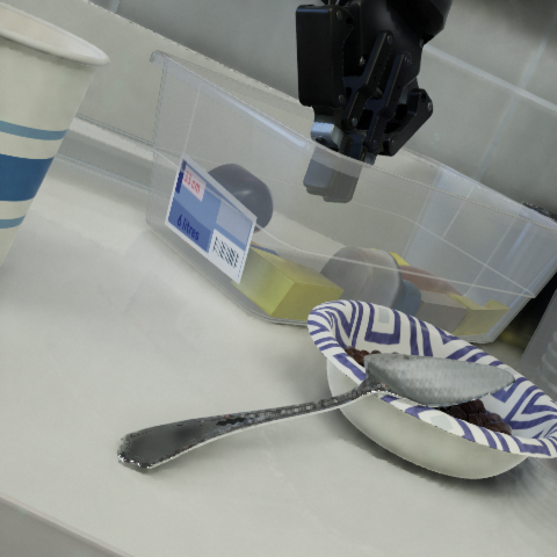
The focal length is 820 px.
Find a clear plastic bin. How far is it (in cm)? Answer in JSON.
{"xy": [474, 246], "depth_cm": 57.6}
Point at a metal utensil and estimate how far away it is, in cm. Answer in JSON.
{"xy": [440, 383], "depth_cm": 39.2}
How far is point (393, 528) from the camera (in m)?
0.33
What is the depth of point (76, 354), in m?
0.35
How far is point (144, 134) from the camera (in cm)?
82.2
